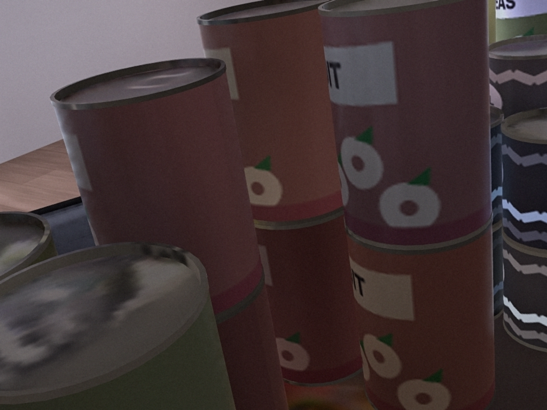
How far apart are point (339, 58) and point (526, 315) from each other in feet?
0.605

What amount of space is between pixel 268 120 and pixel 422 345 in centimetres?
12.2

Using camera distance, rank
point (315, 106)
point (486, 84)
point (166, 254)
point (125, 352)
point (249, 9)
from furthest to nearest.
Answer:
point (249, 9) → point (315, 106) → point (486, 84) → point (166, 254) → point (125, 352)

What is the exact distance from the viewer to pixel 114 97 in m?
0.227

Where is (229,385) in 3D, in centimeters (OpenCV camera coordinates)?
(-1.2, 4.8, 16.4)

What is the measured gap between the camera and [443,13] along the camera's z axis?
0.223m

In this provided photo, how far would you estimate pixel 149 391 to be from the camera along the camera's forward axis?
5.18 inches

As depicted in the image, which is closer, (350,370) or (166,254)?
(166,254)

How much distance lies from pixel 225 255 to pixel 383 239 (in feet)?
0.226

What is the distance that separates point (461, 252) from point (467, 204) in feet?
0.071

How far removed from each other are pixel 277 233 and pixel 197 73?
0.308ft

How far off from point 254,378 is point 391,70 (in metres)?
0.138

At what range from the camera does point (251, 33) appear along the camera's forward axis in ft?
0.871

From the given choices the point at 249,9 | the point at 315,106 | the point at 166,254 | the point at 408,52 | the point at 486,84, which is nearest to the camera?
the point at 166,254

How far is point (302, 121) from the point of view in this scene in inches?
11.08

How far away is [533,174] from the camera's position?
0.300 meters

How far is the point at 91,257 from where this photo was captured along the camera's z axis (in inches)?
7.09

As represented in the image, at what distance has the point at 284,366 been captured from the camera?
34.2cm

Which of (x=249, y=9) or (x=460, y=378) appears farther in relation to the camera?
(x=249, y=9)

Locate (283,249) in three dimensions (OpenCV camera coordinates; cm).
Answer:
(0.5, 2.2, 30.7)

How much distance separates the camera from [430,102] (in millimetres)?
234

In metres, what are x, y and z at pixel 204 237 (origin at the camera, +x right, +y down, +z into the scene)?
(-0.026, 0.012, 0.234)

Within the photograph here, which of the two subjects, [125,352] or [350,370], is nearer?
[125,352]
